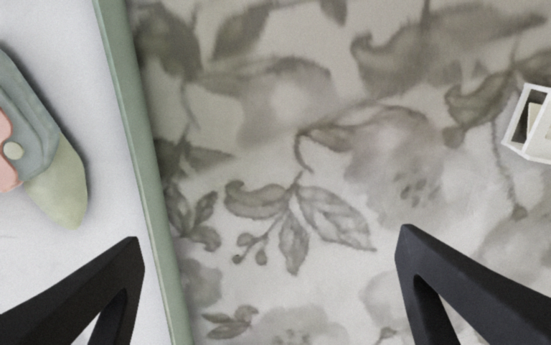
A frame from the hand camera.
| the surface at (107, 95) camera depth | 0.18 m. |
| estimated depth of the surface at (156, 286) | 0.21 m. |
| measured depth of the surface at (468, 310) | 0.08 m. |
| depth of the surface at (450, 256) | 0.09 m. |
